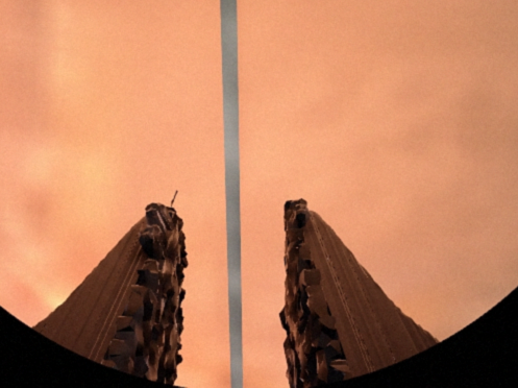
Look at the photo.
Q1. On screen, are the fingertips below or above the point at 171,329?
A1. above

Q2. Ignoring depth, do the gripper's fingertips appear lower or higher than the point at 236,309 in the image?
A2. higher

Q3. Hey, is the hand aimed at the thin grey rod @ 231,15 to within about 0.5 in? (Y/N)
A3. N

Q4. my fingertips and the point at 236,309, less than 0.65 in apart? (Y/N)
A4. N

